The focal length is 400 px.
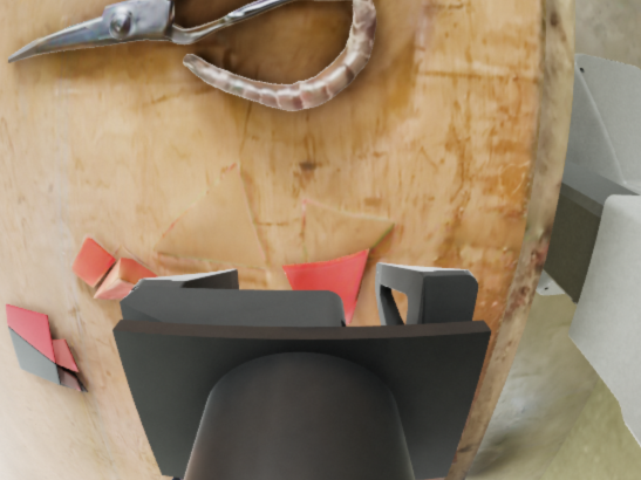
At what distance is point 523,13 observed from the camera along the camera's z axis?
18.8 centimetres

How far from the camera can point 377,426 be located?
0.082 metres

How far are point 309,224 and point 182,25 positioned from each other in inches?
5.51

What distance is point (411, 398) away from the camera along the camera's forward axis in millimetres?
106

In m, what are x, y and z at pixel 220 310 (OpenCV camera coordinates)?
(-0.030, 0.021, 0.115)

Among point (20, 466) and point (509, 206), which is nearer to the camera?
point (509, 206)

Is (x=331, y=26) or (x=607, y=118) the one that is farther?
(x=607, y=118)

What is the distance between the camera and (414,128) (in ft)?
0.715

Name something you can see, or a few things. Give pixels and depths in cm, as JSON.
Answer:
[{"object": "scissors", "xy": [134, 15], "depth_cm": 17.9}]

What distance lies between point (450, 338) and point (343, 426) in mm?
39

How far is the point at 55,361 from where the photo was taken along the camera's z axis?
0.926ft

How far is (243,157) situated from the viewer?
8.80 inches

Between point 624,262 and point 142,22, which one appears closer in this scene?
point 142,22

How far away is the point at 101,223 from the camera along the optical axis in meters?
0.238

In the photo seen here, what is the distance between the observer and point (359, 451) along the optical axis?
0.234 feet

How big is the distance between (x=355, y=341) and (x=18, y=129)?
261mm

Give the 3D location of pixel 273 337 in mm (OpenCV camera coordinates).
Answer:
(-12, 25, 98)

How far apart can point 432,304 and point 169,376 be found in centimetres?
8.5
